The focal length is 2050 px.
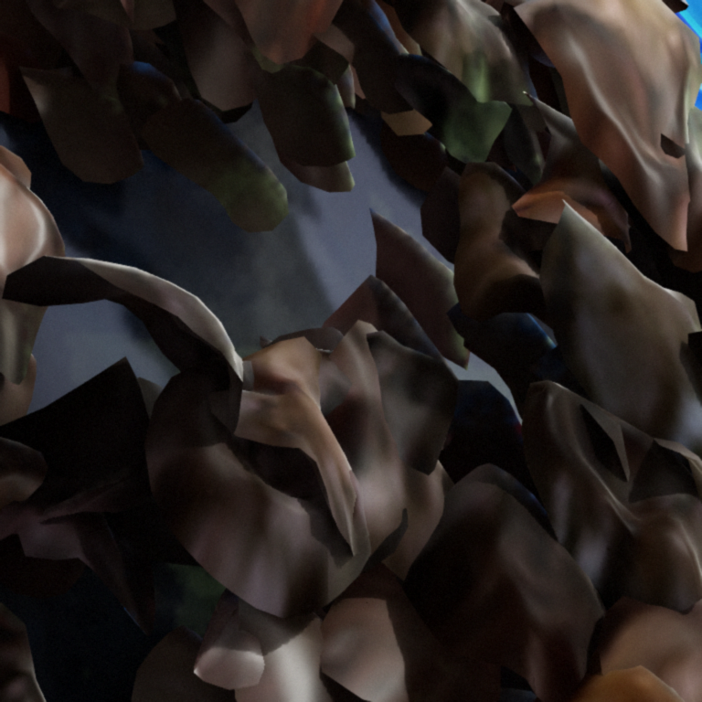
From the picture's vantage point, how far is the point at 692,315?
0.450m

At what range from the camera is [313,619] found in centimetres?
40.2

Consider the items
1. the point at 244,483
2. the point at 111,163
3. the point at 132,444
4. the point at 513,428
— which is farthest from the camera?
the point at 111,163

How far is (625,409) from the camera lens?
42.8 cm

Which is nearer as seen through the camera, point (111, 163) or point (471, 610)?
point (471, 610)

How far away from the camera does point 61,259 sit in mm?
361

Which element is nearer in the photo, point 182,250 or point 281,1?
point 281,1

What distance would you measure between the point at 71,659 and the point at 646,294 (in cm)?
14.2

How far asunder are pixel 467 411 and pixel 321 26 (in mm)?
96

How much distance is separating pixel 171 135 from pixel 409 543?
14.3 centimetres

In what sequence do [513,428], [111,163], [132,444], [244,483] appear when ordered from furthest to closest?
[111,163] > [513,428] > [132,444] > [244,483]

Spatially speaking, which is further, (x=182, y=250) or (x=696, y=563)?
(x=182, y=250)

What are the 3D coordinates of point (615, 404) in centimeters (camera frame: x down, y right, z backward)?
(1.1, 5.5, -42.7)

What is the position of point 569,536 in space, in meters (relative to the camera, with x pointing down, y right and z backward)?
(0.037, 0.044, -0.412)

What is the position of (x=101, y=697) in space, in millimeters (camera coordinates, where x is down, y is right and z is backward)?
(69, -49, -406)

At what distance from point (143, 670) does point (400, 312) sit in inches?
4.33

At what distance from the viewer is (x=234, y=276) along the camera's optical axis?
1.792 feet

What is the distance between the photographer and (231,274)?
54.6cm

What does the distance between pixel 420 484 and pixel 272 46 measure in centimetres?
11.7

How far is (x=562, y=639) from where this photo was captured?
1.300 feet

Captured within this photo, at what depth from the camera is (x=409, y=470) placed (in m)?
0.414

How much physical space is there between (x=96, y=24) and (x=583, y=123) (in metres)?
0.139

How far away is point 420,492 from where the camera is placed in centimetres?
41.4
